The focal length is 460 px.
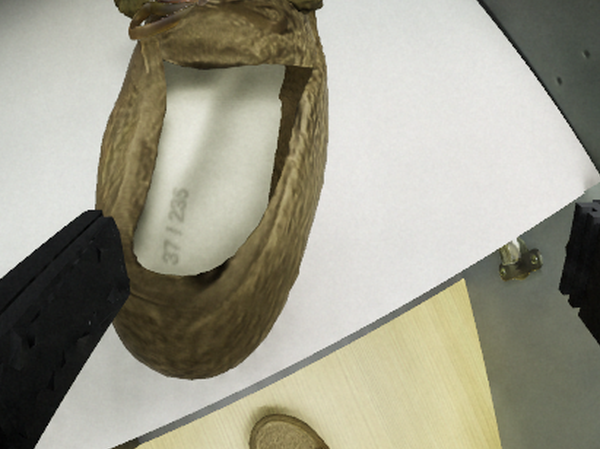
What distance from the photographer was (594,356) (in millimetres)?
253

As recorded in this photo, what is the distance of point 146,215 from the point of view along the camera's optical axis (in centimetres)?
17.9

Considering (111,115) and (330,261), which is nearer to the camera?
(111,115)

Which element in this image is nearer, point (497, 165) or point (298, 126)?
point (298, 126)

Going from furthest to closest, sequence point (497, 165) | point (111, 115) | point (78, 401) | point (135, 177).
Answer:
point (497, 165), point (78, 401), point (111, 115), point (135, 177)

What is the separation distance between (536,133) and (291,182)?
191 mm

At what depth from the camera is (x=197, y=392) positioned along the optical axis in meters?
0.20

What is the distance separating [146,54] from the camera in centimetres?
16.8

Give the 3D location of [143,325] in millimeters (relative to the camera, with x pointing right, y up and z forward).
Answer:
(-46, -30, 130)

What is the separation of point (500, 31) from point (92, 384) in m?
0.33

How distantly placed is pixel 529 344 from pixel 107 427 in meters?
0.31

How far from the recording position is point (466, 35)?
0.28 metres

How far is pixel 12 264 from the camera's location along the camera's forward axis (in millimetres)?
207

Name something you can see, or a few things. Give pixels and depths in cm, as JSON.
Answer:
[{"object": "brown shoe", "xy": [235, 3], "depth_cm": 16.5}]

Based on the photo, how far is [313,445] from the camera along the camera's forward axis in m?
0.46

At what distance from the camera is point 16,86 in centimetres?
23.6

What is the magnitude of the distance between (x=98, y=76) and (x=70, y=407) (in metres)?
0.18

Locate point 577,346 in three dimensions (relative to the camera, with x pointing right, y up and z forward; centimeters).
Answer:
(18.9, -8.5, 27.1)
